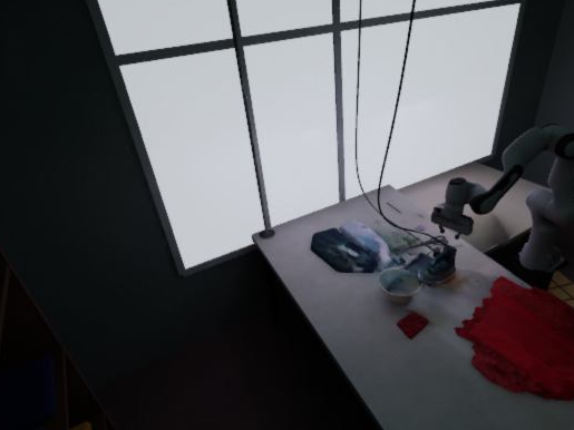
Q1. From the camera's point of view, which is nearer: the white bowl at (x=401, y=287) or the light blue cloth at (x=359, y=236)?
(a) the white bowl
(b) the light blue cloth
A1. a

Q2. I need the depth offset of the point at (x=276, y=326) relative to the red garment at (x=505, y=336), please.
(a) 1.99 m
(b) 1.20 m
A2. b

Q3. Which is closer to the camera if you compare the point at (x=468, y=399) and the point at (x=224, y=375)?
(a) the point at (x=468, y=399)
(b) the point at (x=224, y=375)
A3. a

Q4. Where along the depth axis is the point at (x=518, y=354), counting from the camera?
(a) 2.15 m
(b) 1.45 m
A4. b

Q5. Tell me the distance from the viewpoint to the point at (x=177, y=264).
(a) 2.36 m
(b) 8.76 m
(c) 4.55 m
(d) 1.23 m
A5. a

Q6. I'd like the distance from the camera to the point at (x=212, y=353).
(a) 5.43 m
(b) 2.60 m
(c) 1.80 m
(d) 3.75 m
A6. b

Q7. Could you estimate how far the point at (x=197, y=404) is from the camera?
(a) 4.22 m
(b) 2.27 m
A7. b

